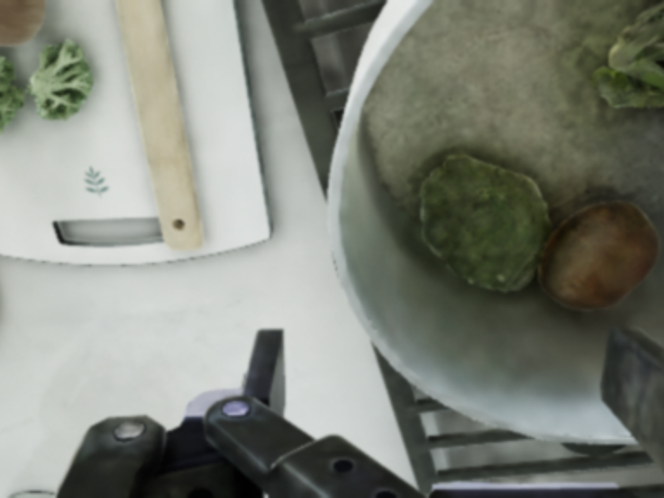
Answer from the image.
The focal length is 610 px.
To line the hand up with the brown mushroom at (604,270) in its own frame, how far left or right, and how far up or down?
94 millimetres to the right, 12 millimetres down.
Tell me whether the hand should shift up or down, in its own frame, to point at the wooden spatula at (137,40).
Up.
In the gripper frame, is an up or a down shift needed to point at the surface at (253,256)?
Down.
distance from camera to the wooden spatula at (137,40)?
~322 millimetres.
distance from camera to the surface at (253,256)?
~405 millimetres.
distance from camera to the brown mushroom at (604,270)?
~268 millimetres.
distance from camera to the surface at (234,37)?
~322 millimetres.
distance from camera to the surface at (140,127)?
~348 millimetres.
